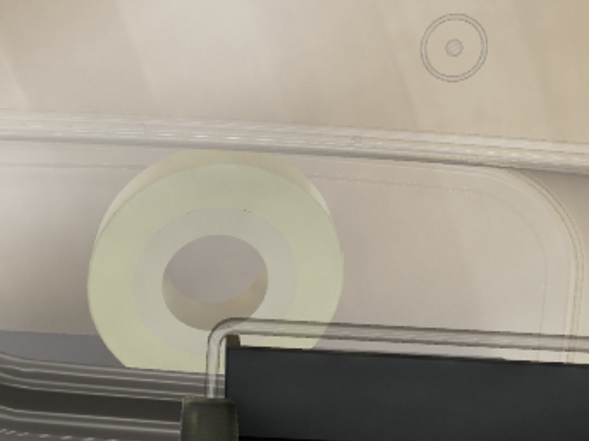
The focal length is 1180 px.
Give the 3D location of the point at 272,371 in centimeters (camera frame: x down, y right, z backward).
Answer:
(2.1, -0.3, -16.2)

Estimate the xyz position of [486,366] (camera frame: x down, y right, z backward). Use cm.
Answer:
(2.0, 2.7, -16.5)

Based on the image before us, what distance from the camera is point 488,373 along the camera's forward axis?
0.542ft

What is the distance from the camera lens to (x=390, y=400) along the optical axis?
162 mm

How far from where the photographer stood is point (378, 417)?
161 mm

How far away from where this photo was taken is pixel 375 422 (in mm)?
161

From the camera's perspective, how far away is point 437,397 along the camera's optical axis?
0.535 ft

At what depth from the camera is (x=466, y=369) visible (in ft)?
0.54

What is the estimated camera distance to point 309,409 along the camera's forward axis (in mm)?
160

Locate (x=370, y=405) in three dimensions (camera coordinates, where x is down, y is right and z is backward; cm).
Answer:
(2.5, 1.0, -16.2)

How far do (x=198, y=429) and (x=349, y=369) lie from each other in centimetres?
2.5

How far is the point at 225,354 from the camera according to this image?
16.6 centimetres

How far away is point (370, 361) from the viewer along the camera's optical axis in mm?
164

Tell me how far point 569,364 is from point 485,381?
12 millimetres
